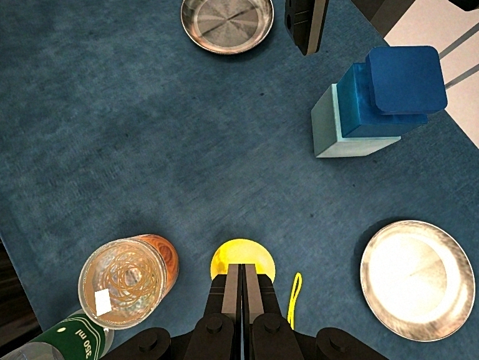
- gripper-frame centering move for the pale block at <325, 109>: right: 10.1 centimetres and up: 12.1 centimetres
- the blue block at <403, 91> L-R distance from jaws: right: 13.4 centimetres
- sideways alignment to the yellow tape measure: right: 6.3 centimetres
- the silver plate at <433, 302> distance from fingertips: 30.0 centimetres
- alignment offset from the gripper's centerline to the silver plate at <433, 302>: right: 23.8 centimetres and down: 11.3 centimetres
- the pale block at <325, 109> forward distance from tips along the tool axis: 15.7 centimetres
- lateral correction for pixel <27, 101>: left
